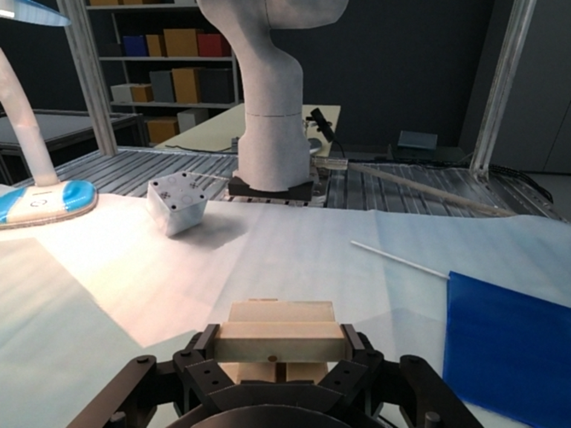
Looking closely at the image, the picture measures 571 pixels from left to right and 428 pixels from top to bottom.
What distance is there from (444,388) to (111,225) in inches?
23.30

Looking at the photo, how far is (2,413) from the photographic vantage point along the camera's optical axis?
28.1 centimetres

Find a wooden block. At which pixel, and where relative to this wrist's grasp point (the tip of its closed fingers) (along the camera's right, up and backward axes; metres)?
[240, 344], offset (-0.022, 0.004, 0.019)

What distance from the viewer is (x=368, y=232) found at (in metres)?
0.55

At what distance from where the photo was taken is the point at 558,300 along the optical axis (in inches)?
15.85

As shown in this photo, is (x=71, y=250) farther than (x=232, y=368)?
Yes

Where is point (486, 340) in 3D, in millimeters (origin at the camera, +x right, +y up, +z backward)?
(219, -138, -343)

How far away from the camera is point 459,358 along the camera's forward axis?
32.5cm

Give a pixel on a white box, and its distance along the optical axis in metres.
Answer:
[178,206], 0.502 metres

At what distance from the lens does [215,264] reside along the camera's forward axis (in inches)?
18.61

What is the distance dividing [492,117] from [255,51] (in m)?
0.58

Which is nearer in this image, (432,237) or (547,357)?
(547,357)

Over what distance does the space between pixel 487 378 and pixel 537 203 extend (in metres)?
0.51

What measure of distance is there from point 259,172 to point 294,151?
0.08 metres

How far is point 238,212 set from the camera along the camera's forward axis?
0.62 meters

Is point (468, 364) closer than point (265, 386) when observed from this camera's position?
No

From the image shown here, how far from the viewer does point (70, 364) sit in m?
0.32

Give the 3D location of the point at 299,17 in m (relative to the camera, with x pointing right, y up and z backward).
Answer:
(0.023, 0.310, -0.498)

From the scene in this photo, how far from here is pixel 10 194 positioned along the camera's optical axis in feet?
2.08
